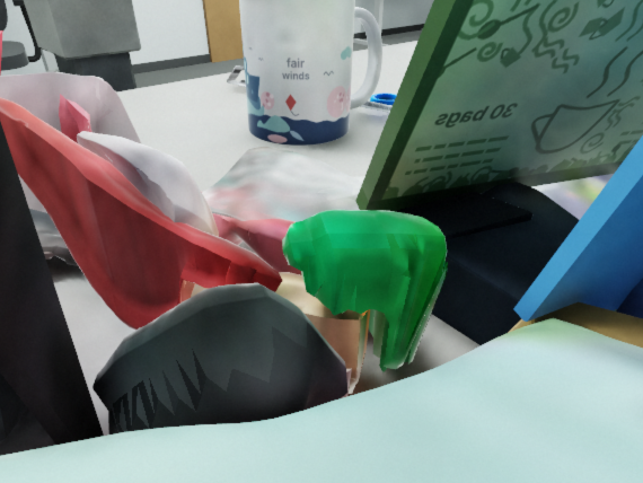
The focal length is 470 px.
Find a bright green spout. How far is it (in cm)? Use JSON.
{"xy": [407, 286], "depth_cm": 12.8}
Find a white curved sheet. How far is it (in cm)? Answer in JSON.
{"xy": [141, 169], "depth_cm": 14.6}
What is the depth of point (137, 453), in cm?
6.1
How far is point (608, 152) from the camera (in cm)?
23.1
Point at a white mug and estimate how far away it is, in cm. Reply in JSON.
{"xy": [305, 82], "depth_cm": 32.5}
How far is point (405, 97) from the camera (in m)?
0.15
